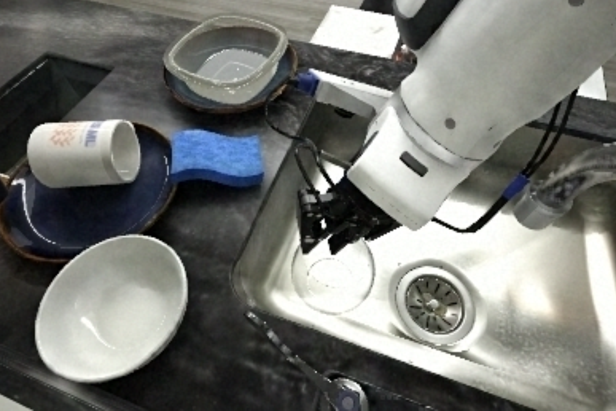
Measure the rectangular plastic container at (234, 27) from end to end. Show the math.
Actual span ≈ 16.8 cm
Edge pixels: (184, 30), (272, 74)
Span in pixels = √((272 − 184)² + (74 − 30)²) = 98 px
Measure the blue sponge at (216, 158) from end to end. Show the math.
Actual span ≈ 11.4 cm
Edge pixels: (171, 155), (262, 162)
Span in pixels = √((262 − 171)² + (162 − 155)²) = 91 px
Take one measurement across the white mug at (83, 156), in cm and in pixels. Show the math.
Actual span ≈ 7.7 cm
Edge pixels: (82, 122), (85, 186)
Span in pixels = √((85 − 82)² + (186 − 122)²) = 64 px
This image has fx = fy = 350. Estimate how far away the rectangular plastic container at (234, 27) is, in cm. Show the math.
Distance = focal length × actual span ÷ span in pixels = 350 × 16.8 ÷ 98 = 60.0 cm
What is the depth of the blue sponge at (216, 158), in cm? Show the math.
Distance = focal length × actual span ÷ span in pixels = 350 × 11.4 ÷ 91 = 43.8 cm
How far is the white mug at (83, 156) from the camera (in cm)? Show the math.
Distance = focal length × actual span ÷ span in pixels = 350 × 7.7 ÷ 64 = 42.1 cm
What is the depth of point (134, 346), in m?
0.350
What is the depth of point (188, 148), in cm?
44.8
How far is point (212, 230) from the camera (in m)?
0.433
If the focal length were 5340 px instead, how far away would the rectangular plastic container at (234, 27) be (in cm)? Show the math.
Distance = focal length × actual span ÷ span in pixels = 5340 × 16.8 ÷ 98 = 915.4 cm
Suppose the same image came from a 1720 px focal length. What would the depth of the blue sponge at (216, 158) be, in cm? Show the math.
Distance = focal length × actual span ÷ span in pixels = 1720 × 11.4 ÷ 91 = 215.5 cm
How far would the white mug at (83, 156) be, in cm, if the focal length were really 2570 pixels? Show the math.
Distance = focal length × actual span ÷ span in pixels = 2570 × 7.7 ÷ 64 = 309.2 cm
